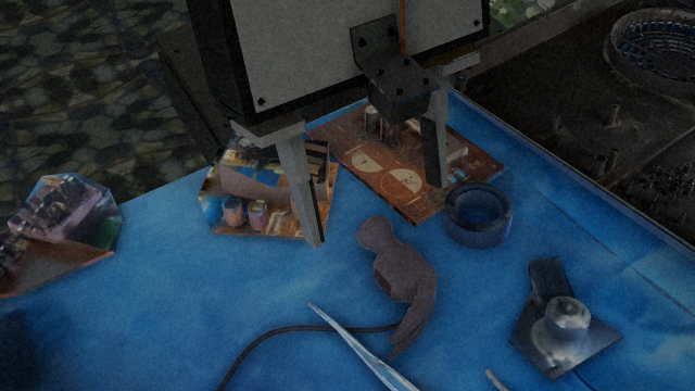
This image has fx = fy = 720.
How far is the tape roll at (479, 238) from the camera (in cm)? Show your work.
Actual size ≈ 4.9 cm
Edge pixels: (444, 216), (512, 216)
Size in pixels = 512 - 444 = 68 px
Distance from the camera = focal length × actual size / size in pixels = 720 × 4.9 / 68 = 51.9 cm
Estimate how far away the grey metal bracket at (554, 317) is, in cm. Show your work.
Actual size ≈ 5.3 cm
Edge pixels: (517, 349), (576, 299)
Size in pixels = √((576 - 517)² + (349 - 299)²) = 77 px
Distance from the camera = focal length × actual size / size in pixels = 720 × 5.3 / 77 = 49.6 cm
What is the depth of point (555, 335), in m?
0.47
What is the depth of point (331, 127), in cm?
62.6
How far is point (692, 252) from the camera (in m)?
0.48
